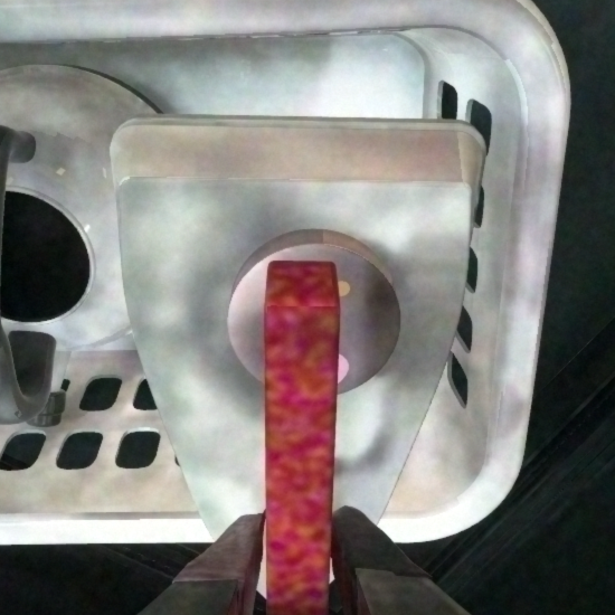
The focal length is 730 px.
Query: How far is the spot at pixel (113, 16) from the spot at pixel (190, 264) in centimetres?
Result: 8.9
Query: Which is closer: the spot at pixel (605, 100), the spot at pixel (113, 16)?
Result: spot at pixel (113, 16)
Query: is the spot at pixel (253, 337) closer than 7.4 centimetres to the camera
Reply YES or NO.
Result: NO
